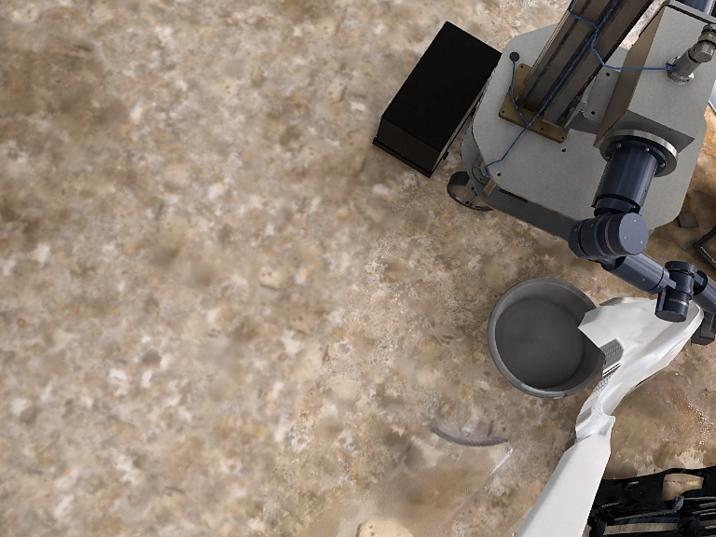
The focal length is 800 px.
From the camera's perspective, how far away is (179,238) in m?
2.377

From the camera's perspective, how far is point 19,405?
2212 mm

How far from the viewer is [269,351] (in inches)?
91.07

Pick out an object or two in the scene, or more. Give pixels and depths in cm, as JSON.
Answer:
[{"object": "dark grey basin", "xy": [534, 323], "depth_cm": 240.4}, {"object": "black box", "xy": [430, 95], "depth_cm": 235.8}]

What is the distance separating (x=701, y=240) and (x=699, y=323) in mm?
357

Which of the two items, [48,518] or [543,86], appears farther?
[48,518]

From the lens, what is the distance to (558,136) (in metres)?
2.106

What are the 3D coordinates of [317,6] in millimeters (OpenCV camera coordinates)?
(-134, -862, 2623)

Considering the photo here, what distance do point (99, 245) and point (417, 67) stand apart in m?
1.081

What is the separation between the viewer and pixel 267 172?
245.6 cm

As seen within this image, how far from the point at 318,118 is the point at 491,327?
853mm

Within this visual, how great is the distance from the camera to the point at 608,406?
7.484 feet

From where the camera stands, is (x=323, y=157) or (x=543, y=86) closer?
(x=543, y=86)

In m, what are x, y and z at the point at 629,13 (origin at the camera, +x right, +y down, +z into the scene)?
(0.544, -0.510, 1.593)

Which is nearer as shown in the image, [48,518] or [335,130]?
[48,518]

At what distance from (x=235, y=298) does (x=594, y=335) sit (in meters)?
1.035

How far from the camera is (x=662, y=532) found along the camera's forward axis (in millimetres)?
2254

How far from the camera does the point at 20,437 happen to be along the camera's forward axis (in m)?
2.190
